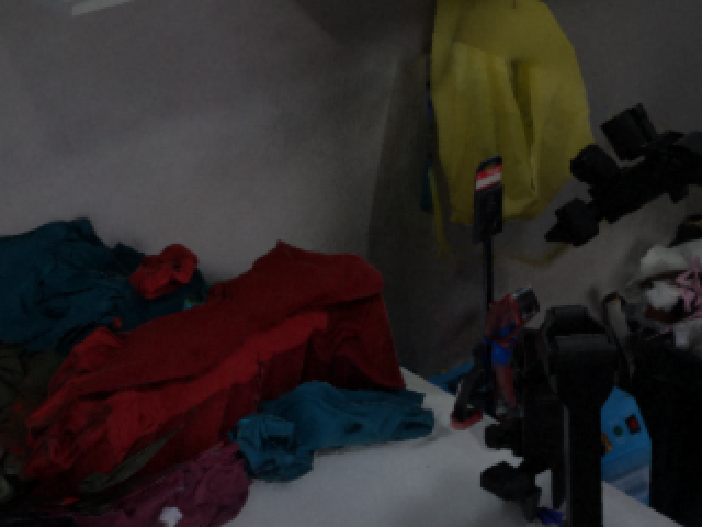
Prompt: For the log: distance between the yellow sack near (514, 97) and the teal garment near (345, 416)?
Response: 70 cm

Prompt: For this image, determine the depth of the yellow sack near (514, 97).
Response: 306 cm

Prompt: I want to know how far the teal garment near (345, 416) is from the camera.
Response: 267 cm

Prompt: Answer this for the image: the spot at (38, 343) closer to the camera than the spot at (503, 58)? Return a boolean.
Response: True

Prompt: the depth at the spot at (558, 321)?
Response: 220 cm

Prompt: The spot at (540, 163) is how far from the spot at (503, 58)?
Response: 19 cm

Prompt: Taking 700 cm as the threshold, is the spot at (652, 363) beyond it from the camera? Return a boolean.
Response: False

